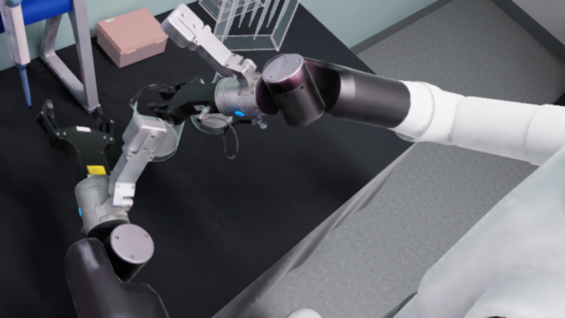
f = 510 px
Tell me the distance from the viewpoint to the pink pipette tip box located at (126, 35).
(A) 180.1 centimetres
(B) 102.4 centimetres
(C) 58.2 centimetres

(B) 102.4 centimetres

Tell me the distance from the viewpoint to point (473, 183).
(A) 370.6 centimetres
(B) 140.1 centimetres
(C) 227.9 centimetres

(C) 227.9 centimetres

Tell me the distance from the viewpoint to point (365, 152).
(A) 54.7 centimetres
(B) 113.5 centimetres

(B) 113.5 centimetres

